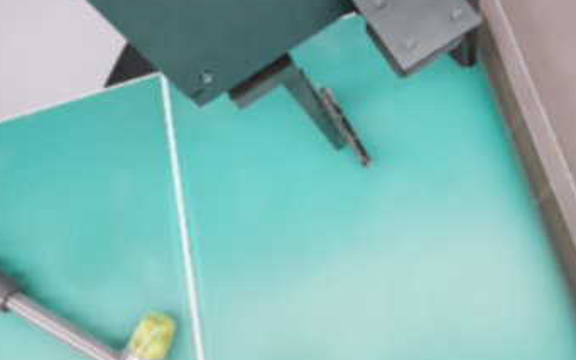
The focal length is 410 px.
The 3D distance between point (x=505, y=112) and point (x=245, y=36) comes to 0.16 m.
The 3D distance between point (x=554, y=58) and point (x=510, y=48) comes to 0.03 m.
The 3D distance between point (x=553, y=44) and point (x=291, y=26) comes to 0.17 m.
